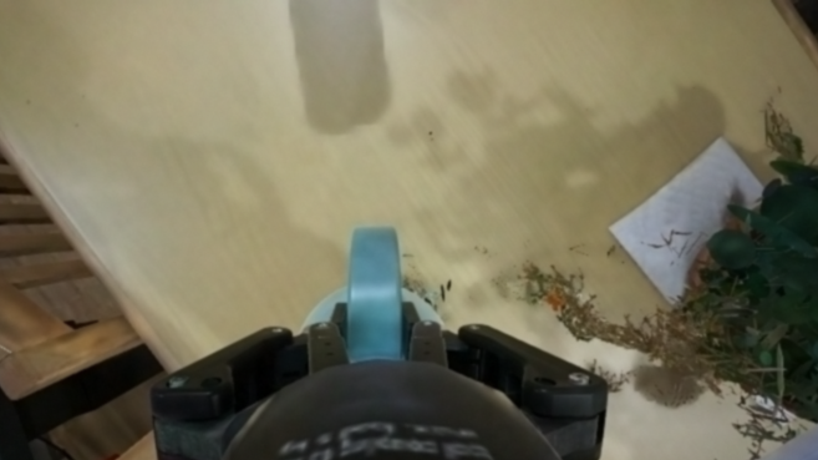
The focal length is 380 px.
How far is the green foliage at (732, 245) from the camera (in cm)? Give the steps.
Actual span ≈ 2.3 cm
Edges: (732, 229), (732, 268)
Span in the image = 268 - 229 = 39 px
Depth = focal length · actual span / span in the image = 380 · 2.3 / 39 = 22.4 cm
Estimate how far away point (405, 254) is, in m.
0.40
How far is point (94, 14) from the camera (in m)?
0.41
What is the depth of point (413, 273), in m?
0.41
